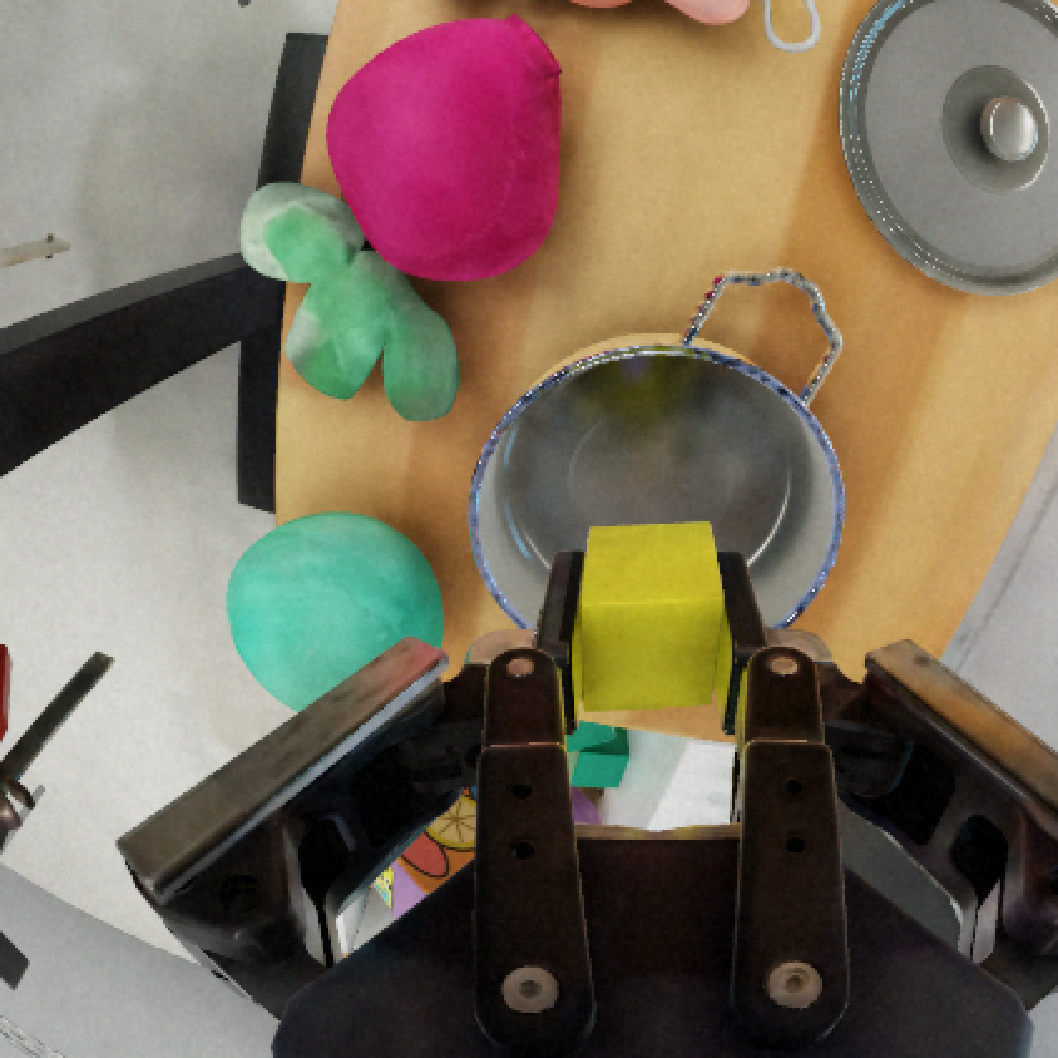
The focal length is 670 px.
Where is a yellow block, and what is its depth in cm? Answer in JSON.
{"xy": [663, 587], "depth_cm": 12.5}
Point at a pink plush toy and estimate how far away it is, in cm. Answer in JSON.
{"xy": [432, 104], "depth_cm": 11.7}
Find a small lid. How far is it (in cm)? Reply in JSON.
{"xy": [966, 196], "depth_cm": 16.2}
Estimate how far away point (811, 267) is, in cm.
17.6
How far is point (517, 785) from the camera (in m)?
0.07
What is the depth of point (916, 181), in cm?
16.2
